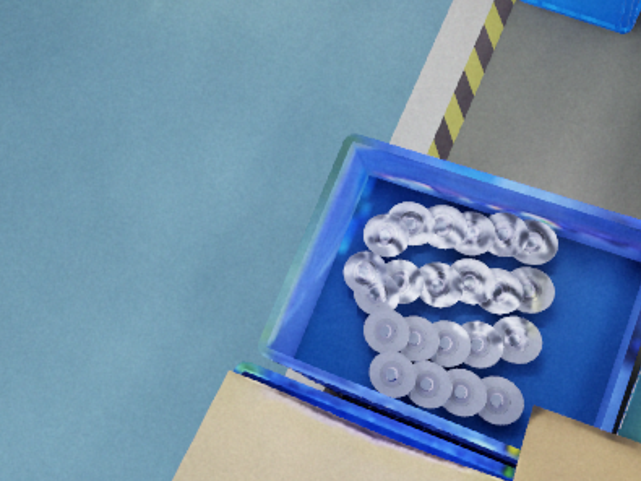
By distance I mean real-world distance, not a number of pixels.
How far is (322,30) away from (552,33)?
0.645 m

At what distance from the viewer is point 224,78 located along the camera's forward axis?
2420mm

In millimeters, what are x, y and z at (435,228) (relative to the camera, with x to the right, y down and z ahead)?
(223, -24, 1603)

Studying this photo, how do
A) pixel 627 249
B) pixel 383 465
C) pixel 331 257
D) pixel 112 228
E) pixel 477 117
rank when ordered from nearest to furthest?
pixel 383 465 < pixel 627 249 < pixel 331 257 < pixel 477 117 < pixel 112 228

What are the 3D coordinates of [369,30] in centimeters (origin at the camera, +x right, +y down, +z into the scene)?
(13.9, -59.9, 235.6)

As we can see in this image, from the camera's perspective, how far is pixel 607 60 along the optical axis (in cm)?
216.7

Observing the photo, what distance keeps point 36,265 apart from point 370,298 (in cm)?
120.5

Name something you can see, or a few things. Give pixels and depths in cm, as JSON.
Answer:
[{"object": "blue crate", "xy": [482, 187], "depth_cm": 151.2}]

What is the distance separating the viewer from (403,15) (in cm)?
234.4

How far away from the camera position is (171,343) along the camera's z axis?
7.308 feet

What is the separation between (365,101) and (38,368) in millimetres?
1161

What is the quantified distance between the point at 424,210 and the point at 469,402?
372 millimetres

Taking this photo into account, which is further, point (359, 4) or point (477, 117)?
point (359, 4)

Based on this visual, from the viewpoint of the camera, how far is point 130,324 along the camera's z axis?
7.449 ft

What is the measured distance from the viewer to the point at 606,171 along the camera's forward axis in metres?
2.086

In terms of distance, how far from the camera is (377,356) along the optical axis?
1566 mm

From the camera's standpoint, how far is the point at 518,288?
4.997 ft

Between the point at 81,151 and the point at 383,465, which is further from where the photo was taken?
the point at 81,151
